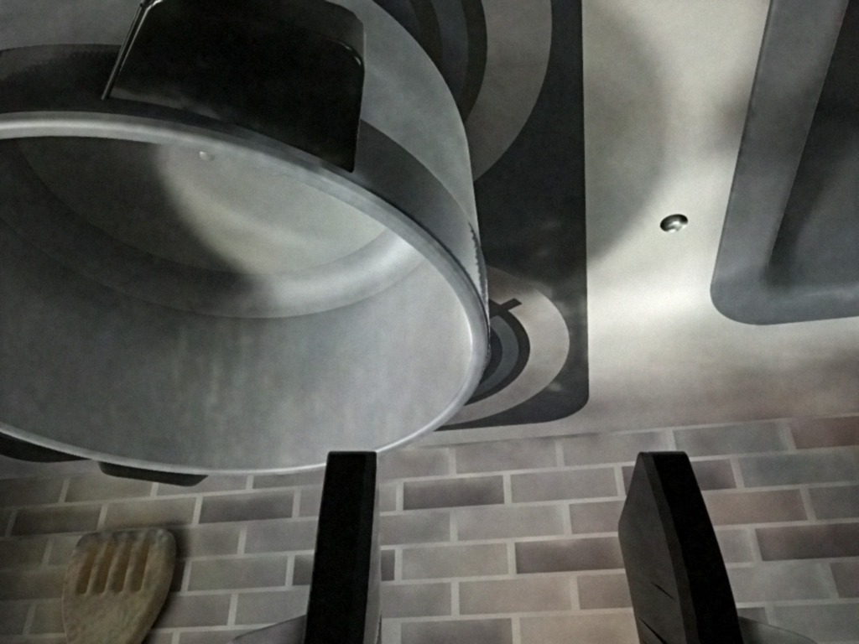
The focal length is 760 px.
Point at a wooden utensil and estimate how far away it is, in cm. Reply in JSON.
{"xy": [110, 568], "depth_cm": 31.8}
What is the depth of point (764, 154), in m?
0.184
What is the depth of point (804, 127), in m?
0.177
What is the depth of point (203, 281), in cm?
22.4
